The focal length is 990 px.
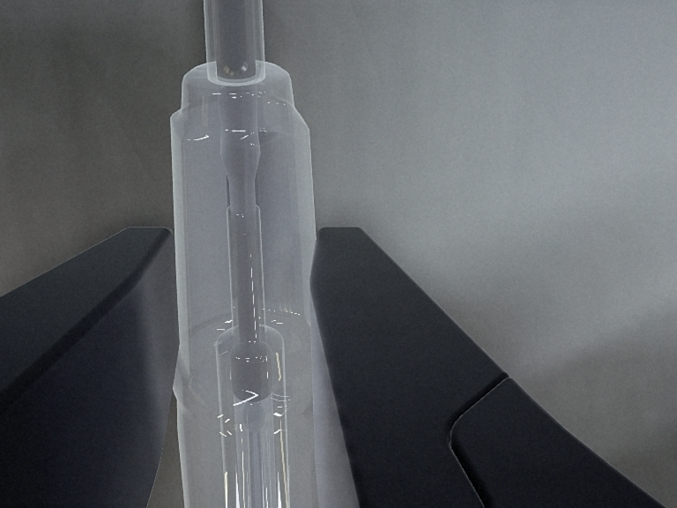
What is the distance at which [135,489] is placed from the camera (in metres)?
0.079

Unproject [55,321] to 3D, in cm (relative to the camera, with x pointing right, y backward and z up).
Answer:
(-1.9, -6.8, -0.5)

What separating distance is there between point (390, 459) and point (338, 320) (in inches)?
0.74

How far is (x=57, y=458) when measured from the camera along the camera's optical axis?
0.064 meters

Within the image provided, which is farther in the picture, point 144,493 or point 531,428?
point 144,493

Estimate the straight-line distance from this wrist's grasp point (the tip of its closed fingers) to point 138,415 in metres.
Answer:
0.019

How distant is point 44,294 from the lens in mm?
73

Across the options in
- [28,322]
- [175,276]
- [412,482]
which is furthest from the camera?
[175,276]

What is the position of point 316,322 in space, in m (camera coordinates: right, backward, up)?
(-0.002, -0.070, -0.005)

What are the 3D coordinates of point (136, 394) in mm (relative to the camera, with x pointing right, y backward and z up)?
(-16, -78, -11)

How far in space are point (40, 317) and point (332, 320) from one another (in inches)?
0.79

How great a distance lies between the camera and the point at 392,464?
0.049 metres

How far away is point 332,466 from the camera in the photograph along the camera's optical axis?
0.063 metres

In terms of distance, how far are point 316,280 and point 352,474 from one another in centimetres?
2.8

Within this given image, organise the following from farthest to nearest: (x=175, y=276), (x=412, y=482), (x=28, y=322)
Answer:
(x=175, y=276), (x=28, y=322), (x=412, y=482)

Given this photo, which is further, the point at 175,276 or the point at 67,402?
the point at 175,276

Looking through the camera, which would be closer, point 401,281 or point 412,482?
point 412,482

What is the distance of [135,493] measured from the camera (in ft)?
0.260

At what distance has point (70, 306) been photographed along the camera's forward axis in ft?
0.231

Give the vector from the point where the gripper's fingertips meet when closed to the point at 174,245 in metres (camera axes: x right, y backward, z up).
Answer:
(-0.005, 0.003, 0.003)

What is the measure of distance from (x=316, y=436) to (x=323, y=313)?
15 mm

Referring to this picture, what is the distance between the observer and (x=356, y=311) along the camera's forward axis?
0.069m

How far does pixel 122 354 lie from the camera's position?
0.074m

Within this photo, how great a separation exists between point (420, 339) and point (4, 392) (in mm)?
25
